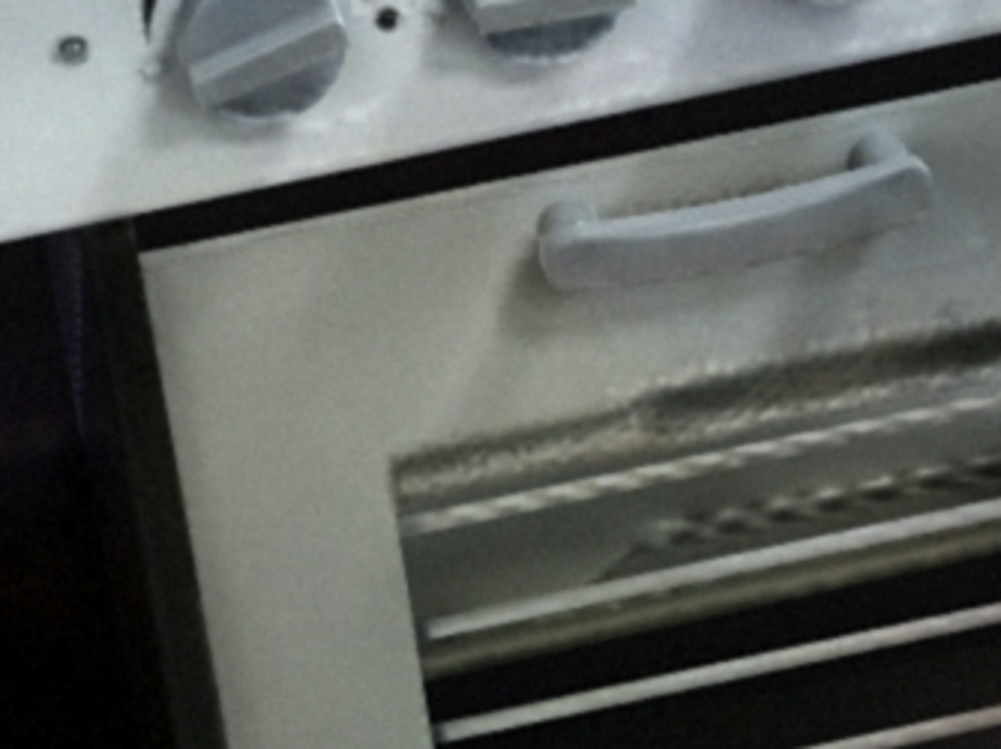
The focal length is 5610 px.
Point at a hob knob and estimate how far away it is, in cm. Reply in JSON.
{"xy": [286, 37], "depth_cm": 132.2}
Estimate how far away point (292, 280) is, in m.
1.376
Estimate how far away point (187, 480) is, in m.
1.391
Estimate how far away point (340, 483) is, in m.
1.400
